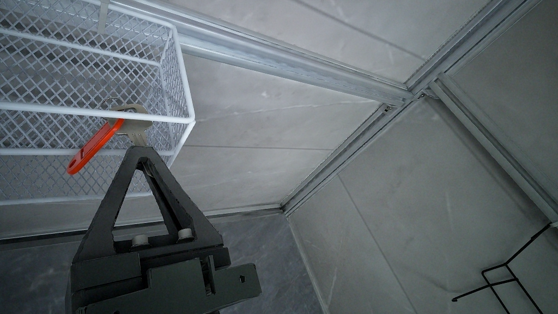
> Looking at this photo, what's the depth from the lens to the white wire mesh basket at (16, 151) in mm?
165
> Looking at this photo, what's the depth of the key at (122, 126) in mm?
173
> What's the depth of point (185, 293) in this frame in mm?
99
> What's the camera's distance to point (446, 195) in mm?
479
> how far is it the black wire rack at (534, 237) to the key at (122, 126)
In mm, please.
497
